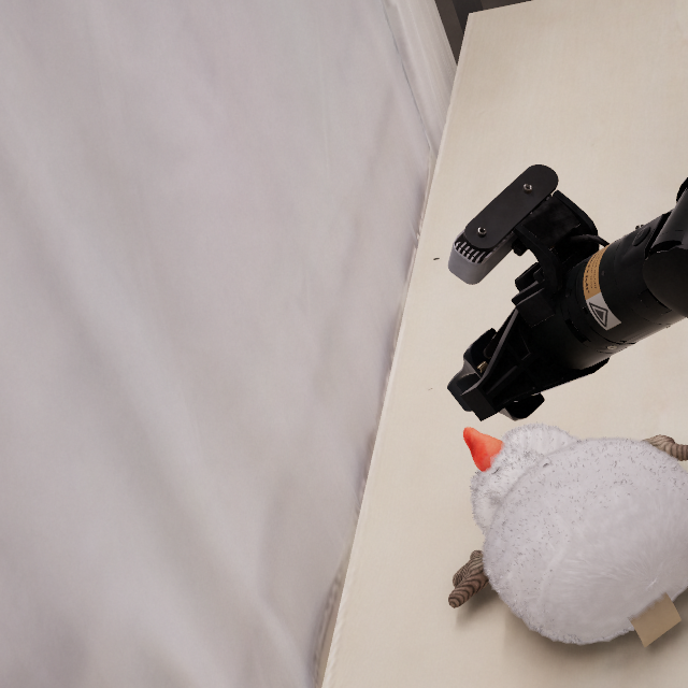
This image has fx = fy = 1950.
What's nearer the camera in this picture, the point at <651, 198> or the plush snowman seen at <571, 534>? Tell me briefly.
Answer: The plush snowman seen at <571, 534>, it seems.
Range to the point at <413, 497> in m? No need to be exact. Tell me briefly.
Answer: The depth is 1.6 metres.
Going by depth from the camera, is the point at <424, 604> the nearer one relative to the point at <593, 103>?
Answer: Yes
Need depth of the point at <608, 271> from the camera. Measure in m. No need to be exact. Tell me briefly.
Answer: 1.1 metres.
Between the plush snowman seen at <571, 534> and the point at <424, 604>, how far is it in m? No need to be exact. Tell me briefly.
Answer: It comes to 0.2 metres.
